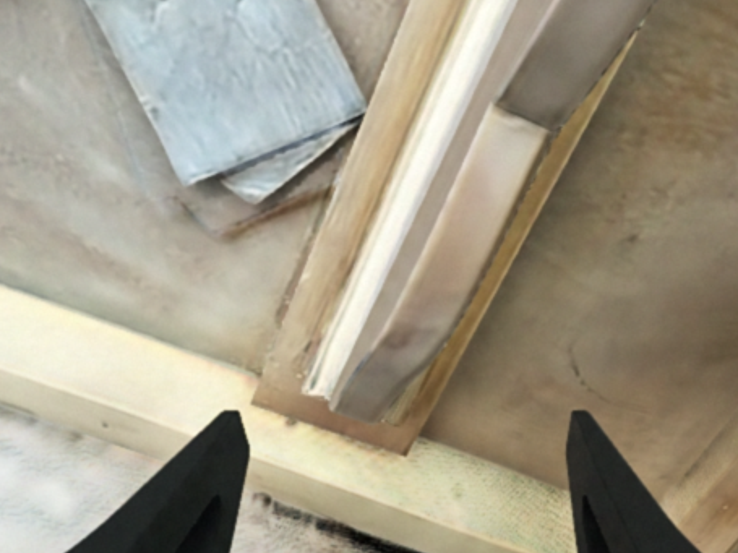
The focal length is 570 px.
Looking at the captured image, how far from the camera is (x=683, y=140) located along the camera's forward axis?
18.7 cm

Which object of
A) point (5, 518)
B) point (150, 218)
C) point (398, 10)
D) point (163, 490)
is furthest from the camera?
point (150, 218)

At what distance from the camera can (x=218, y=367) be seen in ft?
0.859

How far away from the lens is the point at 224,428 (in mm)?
116

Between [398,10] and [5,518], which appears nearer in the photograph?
[398,10]

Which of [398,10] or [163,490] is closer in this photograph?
[163,490]

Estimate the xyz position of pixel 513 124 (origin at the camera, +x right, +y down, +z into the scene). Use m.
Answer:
(0.032, -0.033, 0.117)

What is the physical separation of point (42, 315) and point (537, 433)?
21.3cm

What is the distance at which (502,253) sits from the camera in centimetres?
20.1

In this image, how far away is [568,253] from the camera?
0.706 feet

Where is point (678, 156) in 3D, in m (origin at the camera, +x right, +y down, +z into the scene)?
(0.114, -0.044, 0.190)

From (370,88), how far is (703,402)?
7.72 inches

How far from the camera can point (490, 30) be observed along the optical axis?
0.488 feet

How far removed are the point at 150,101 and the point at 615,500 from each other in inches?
7.29

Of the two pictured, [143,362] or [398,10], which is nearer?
[398,10]

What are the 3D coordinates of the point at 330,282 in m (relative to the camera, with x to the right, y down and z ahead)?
(-0.013, 0.001, 0.216)

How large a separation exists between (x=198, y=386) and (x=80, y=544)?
0.530 ft

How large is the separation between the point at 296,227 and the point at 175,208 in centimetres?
4.6

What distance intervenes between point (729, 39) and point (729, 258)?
3.34 inches

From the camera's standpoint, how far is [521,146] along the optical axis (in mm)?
118

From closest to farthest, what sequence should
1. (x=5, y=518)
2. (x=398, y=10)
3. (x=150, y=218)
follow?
(x=398, y=10)
(x=5, y=518)
(x=150, y=218)

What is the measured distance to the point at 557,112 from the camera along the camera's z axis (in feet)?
0.362

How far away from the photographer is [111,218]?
9.24 inches
